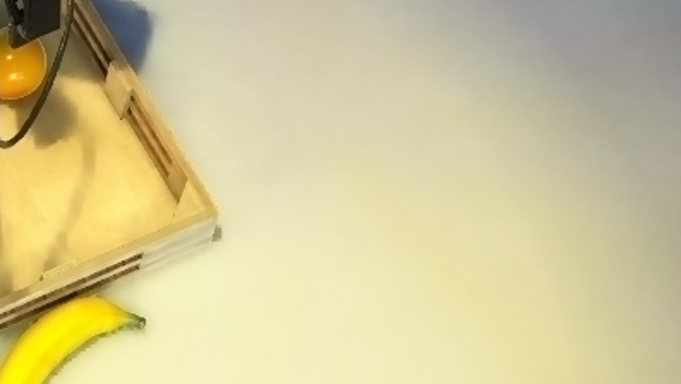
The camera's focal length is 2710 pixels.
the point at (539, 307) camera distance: 2.3 m
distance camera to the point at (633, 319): 2.3 m
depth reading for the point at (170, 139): 2.2 m
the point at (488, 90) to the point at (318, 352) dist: 0.3 m
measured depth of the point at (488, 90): 2.4 m
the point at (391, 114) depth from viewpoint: 2.3 m
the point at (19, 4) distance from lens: 2.3 m
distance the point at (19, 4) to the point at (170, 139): 0.2 m
